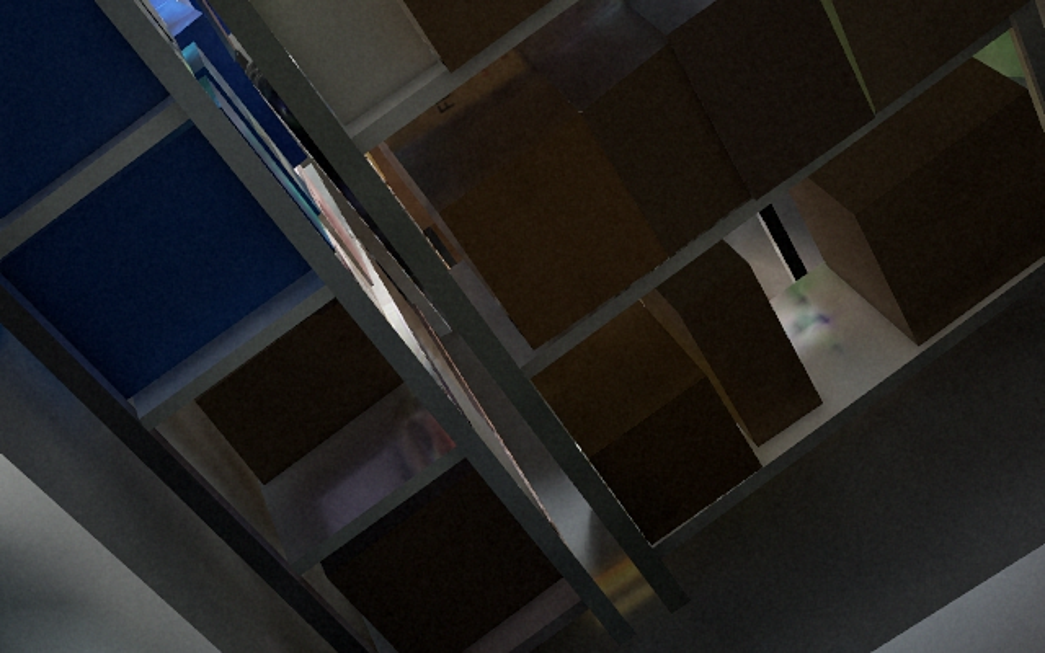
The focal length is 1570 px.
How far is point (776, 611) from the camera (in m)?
2.418
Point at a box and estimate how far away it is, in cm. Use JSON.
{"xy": [756, 93], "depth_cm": 207.1}
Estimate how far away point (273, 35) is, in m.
1.793
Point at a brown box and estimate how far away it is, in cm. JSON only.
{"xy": [668, 165], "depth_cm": 208.8}
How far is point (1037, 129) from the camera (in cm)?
232.5
